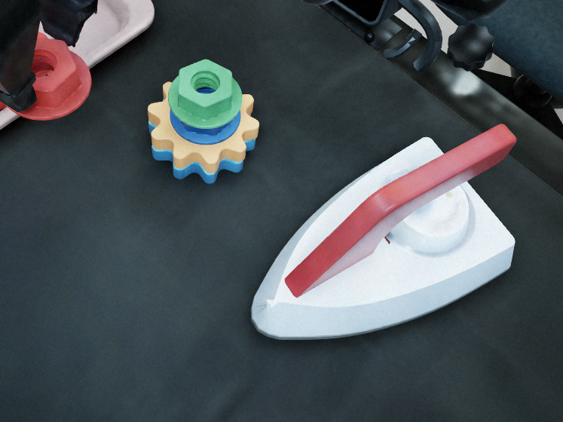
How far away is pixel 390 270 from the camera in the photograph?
27.6 centimetres

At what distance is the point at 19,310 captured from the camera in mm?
273

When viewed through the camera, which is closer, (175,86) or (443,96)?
(175,86)

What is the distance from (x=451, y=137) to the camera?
34.4 cm

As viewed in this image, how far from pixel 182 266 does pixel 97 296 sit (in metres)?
0.039

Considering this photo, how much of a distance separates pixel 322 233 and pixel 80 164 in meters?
0.125

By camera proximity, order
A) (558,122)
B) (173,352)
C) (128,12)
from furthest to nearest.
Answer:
(558,122) > (128,12) > (173,352)

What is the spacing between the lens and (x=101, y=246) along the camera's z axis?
291 mm

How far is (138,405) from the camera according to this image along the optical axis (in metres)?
0.261

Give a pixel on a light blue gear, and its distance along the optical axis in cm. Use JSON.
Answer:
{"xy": [230, 164], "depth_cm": 31.2}

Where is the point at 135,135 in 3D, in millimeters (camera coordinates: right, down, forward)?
(-74, -39, 321)

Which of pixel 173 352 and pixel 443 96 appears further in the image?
pixel 443 96

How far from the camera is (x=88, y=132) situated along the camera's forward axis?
31.8 centimetres

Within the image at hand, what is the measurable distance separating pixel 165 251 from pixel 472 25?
20.3 cm

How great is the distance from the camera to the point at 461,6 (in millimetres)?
106

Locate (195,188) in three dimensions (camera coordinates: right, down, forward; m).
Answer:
(-0.042, -0.011, 0.311)

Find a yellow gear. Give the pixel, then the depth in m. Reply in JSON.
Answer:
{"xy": [247, 126], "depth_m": 0.307}

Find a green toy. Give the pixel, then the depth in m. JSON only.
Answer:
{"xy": [181, 105], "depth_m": 0.285}

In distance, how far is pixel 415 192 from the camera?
0.780ft

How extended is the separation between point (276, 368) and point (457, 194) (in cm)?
11.3
